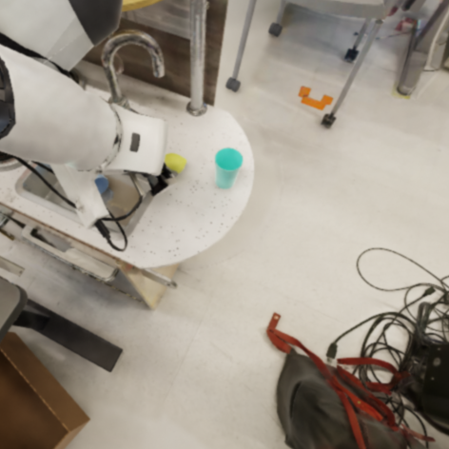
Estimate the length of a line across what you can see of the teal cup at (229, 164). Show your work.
Actual size ~ 7.3 cm
Edge pixels: (229, 147), (229, 188)
Size in the image = 188 - 147 = 41 px
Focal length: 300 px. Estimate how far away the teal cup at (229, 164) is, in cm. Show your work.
Depth = focal length * actual size / size in the image = 300 * 7.3 / 41 = 53.4 cm
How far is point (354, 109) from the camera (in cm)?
137.7
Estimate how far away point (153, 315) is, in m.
1.034
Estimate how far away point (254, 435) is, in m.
0.902
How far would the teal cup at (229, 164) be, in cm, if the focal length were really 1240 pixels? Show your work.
Depth = focal length * actual size / size in the image = 1240 * 7.3 / 41 = 220.8 cm
